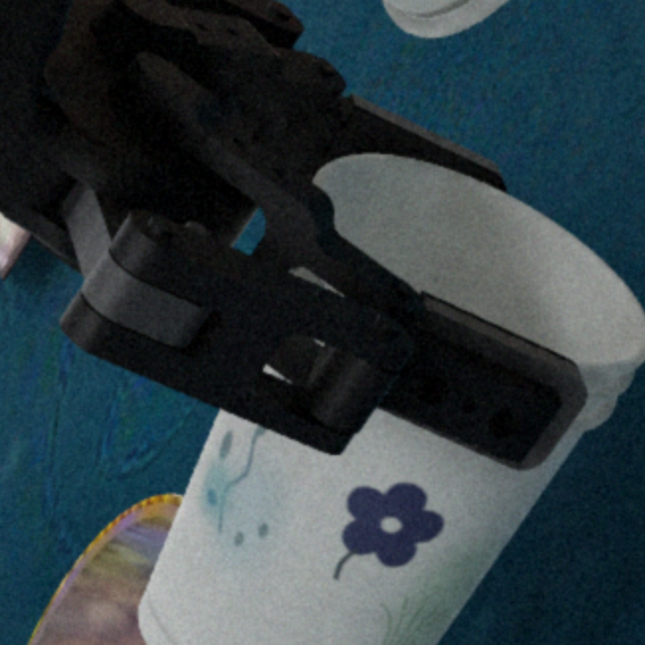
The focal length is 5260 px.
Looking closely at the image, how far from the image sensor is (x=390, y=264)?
1.027m

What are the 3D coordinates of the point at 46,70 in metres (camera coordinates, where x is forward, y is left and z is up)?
(0.938, 0.049, 0.045)

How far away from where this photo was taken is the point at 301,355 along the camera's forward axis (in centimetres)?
94.8

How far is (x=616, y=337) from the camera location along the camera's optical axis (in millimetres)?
1010

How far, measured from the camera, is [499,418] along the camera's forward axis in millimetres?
960

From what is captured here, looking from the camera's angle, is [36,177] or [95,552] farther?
[95,552]

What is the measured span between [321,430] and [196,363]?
28 mm

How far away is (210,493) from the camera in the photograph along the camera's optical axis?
3.289 ft

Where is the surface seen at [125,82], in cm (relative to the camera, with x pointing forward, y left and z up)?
(94.4, 3.5, 4.3)

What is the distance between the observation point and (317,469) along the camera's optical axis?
98.2cm

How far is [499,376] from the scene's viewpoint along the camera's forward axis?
0.952 metres

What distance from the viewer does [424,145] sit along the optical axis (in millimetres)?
1019

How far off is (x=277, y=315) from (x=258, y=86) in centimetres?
9.4

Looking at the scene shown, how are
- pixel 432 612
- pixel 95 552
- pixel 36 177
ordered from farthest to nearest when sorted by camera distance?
pixel 95 552, pixel 432 612, pixel 36 177

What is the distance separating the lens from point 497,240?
1026 millimetres

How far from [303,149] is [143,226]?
118mm

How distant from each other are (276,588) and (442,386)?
0.214ft

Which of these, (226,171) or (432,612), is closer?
(226,171)

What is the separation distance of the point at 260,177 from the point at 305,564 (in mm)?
88

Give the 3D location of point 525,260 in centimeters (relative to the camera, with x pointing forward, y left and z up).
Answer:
(102.6, -4.0, 1.2)

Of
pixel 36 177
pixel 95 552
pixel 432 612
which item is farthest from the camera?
pixel 95 552

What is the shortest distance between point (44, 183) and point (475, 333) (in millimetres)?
86
